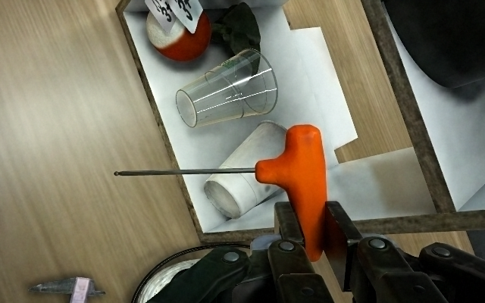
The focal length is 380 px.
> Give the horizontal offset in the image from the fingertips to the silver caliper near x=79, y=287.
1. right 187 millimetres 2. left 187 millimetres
2
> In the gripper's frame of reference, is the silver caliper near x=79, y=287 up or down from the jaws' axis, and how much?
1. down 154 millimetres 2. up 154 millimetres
1
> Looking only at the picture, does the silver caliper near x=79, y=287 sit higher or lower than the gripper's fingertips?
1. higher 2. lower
2
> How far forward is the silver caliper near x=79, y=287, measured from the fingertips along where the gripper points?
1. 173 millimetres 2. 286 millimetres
1
